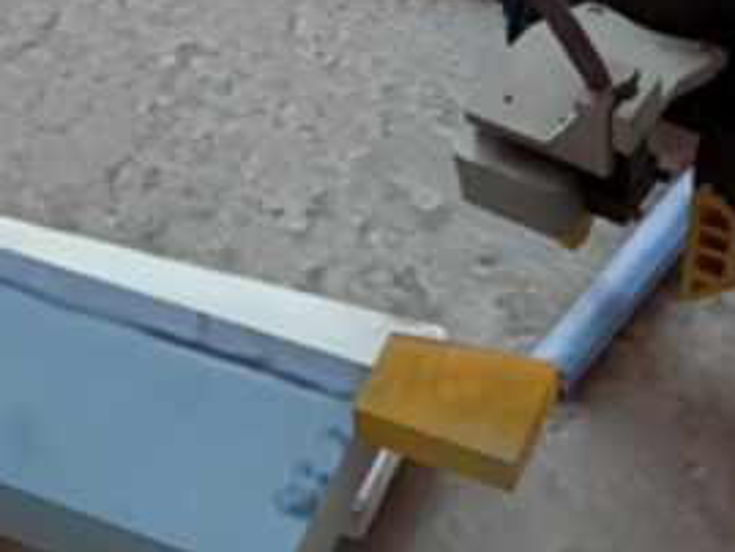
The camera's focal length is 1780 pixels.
The point at (577, 47) and the point at (479, 91): distance?
(A) 3.0 cm (B) 5.4 cm
Answer:
B
How far off is the point at (397, 408) from whoever took this picture?
(A) 27.2 cm (B) 7.8 cm (C) 14.5 cm (D) 51.1 cm
Answer:
D
How far into the scene is the point at (577, 47), counting from the camera?
(A) 76.7 cm (B) 50.1 cm (C) 32.7 cm
Answer:
B
the point at (457, 378) further than 100 cm from cam
(A) Yes (B) No
Answer:
B
How distant is the point at (116, 542) from the point at (397, 408)?
(A) 8.9 cm (B) 12.8 cm
Answer:
A
How far is the point at (116, 542) from me, looking through this camera?
(A) 25.3 cm (B) 50.6 cm
Answer:
B
